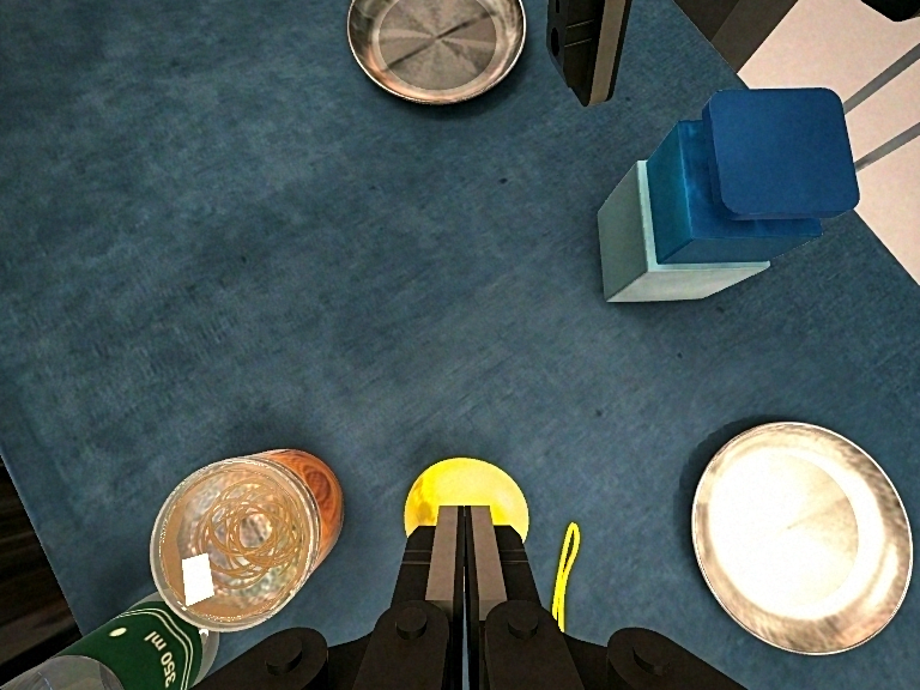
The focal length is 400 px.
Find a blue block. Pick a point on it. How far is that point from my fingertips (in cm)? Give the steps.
Where the fingertips would meet: pixel (464, 553), depth ≈ 10.2 cm
Blue block: pixel (775, 175), depth ≈ 17.0 cm
Forward = object depth - fingertip depth = 17.0 - 10.2 = 6.8 cm
Right of the fingertips ≈ 13.4 cm
Down from the fingertips ≈ -12.6 cm
Total distance = √(forward² + right² + down²) = √(6.8² + 13.4² + (-12.6)²) = 19.6 cm
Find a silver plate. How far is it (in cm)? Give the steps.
Pixel: (831, 580)
Opposite edges: (727, 613), (877, 463)
Apparent span = √((877 - 727)² + (613 - 463)²) = 212 px
Physical span ≈ 13.8 cm
Distance from the camera = focal length · physical span / apparent span = 400 · 13.8 / 212 = 26.0 cm
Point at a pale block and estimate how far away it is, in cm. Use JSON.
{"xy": [625, 210], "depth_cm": 24.6}
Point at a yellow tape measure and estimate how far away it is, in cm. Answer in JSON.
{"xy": [561, 591], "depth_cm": 25.4}
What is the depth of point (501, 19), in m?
0.32
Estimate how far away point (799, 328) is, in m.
0.28
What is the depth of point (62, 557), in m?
0.25
